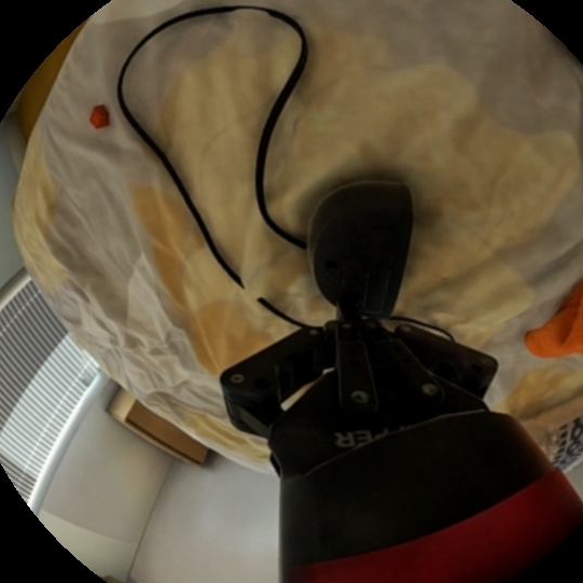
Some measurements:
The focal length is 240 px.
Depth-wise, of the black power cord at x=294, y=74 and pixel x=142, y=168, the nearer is the black power cord at x=294, y=74.
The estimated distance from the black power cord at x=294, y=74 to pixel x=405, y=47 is 6.3 cm.
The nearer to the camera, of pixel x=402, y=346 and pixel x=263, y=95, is pixel x=402, y=346.
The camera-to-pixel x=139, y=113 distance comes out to 13.0 cm.
